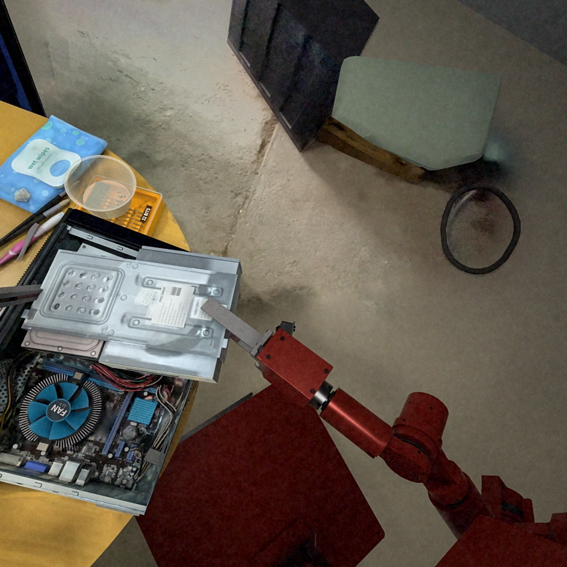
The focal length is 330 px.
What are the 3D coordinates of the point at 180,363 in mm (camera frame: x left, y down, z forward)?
(129, 100, 419)

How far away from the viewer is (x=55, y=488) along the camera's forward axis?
428 millimetres

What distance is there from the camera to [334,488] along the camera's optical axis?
1.018 m

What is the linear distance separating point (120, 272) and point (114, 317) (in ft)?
0.217

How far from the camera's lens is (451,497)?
1.344 ft

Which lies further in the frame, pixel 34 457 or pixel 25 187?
pixel 25 187

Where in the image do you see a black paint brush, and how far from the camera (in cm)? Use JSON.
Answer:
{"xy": [48, 213], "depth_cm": 60.8}

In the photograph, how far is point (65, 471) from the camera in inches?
18.79

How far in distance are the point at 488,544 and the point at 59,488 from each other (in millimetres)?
493

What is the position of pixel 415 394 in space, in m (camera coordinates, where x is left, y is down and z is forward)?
(-0.176, 0.147, 0.445)

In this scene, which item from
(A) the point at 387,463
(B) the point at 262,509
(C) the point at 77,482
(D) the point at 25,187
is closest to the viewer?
(A) the point at 387,463

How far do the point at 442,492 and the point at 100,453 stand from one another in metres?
0.492

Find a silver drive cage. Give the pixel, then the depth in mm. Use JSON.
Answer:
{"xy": [77, 294], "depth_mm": 448}

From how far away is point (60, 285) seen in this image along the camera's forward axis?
453mm

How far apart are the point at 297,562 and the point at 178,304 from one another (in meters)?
0.851

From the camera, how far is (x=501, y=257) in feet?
6.209

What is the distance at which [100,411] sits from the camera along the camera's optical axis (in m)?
0.535

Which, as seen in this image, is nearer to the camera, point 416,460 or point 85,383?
point 416,460

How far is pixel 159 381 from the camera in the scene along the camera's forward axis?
57.2 cm
